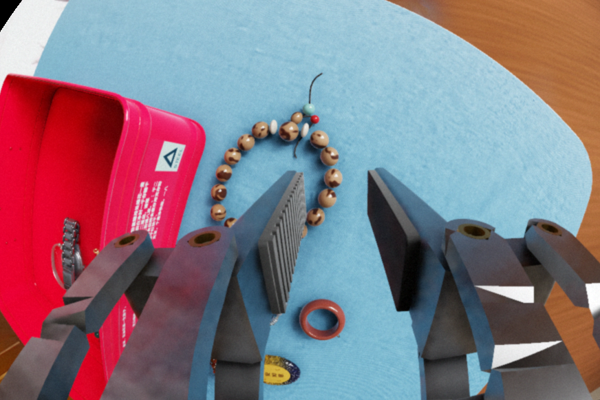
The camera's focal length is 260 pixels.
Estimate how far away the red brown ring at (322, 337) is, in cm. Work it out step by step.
True span: about 2.8 cm
Edge pixels: (299, 319), (345, 319)
Apparent span = 345 - 299 = 46 px
Distance from the camera = focal length * true span / apparent span = 260 * 2.8 / 46 = 15.8 cm
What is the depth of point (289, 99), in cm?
13.8
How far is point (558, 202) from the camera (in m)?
0.14
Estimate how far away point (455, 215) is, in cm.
14.5
